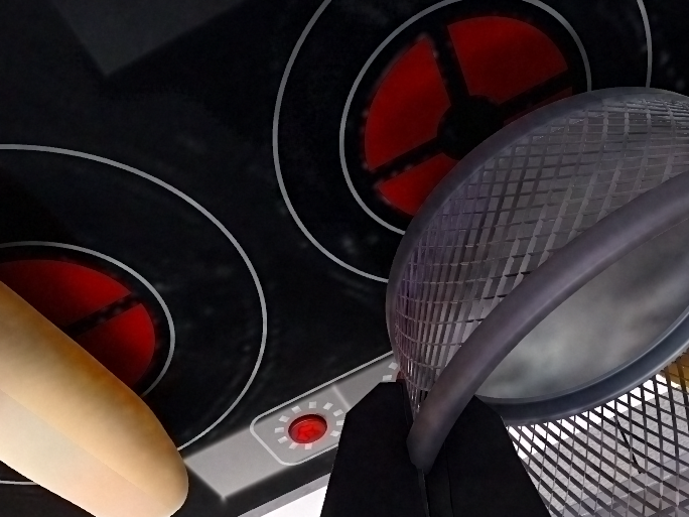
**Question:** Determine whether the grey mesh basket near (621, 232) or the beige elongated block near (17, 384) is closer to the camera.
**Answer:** grey mesh basket

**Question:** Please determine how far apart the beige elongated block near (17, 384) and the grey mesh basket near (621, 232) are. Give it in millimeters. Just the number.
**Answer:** 113

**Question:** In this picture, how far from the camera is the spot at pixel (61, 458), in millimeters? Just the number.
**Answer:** 139

